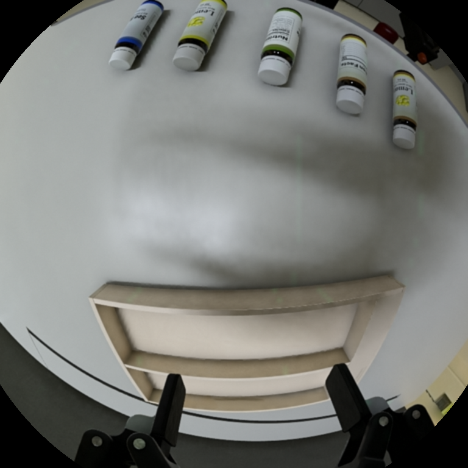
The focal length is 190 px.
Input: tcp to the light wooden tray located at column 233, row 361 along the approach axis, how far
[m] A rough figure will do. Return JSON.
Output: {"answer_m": 0.06}
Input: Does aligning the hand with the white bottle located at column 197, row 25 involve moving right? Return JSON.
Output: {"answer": false}
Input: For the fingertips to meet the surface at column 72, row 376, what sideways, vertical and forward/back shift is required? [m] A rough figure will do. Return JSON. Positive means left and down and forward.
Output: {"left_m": 0.36, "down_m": 0.26, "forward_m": 0.07}
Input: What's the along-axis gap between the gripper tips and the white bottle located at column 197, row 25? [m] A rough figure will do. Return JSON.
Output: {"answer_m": 0.04}
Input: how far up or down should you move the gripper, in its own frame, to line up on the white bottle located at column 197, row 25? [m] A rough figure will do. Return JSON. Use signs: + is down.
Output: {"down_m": -0.22}
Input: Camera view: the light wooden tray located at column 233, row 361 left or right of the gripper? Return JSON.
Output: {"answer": "left"}
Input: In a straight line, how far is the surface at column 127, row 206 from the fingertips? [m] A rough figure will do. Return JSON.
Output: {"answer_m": 0.14}
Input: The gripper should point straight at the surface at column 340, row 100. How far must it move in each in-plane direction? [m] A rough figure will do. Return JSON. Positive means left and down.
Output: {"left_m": -0.06, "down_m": -0.16}
